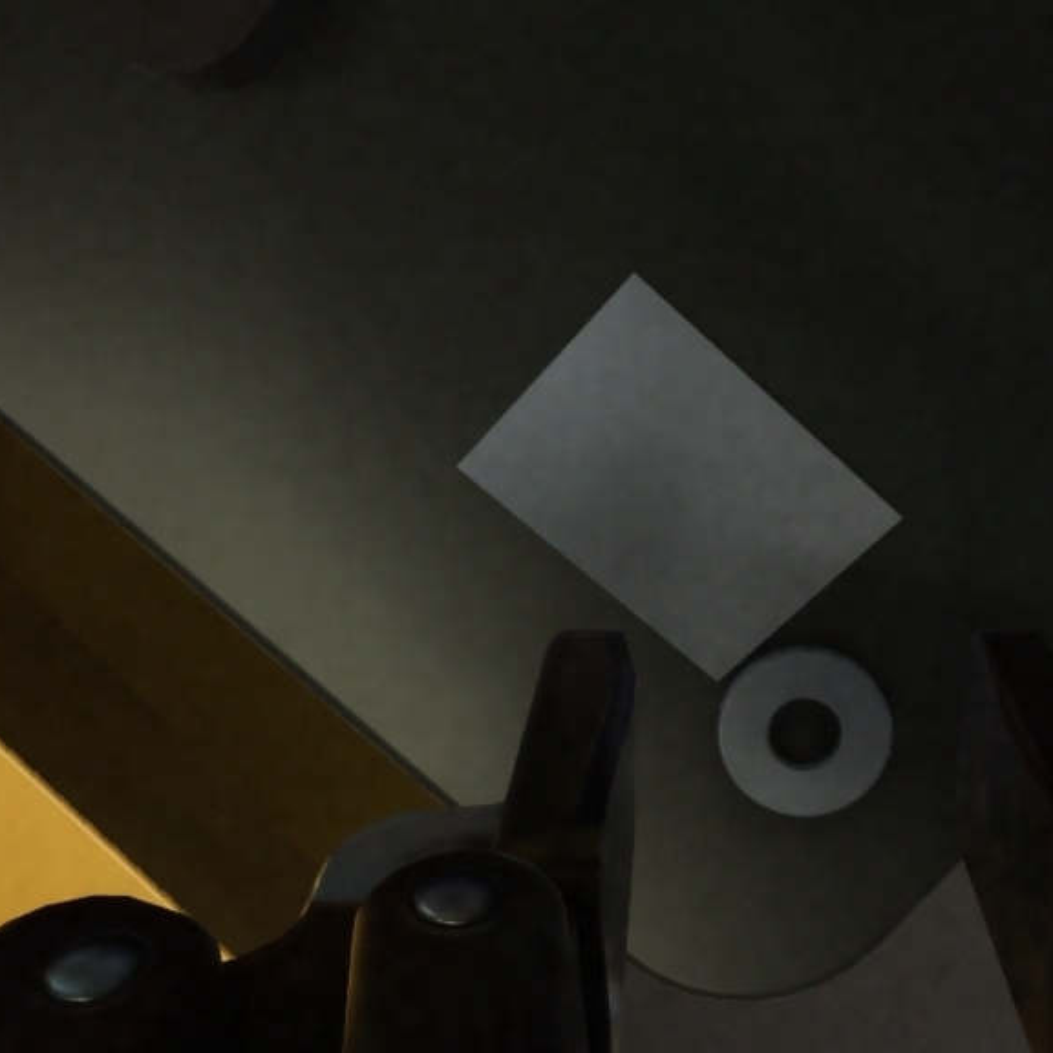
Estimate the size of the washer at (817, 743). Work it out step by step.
Actual size ≈ 2.0 cm
Edge pixels: (744, 670), (866, 793)
Size in the image = √((866 - 744)² + (793 - 670)²) = 173 px
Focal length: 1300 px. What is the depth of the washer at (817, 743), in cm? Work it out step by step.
Depth = focal length · actual size / size in the image = 1300 · 2.0 / 173 = 15.0 cm
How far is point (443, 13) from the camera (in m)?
0.140
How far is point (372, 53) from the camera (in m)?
0.140
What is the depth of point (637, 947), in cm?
15.3
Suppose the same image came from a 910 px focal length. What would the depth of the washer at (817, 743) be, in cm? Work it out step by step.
Depth = focal length · actual size / size in the image = 910 · 2.0 / 173 = 10.5 cm
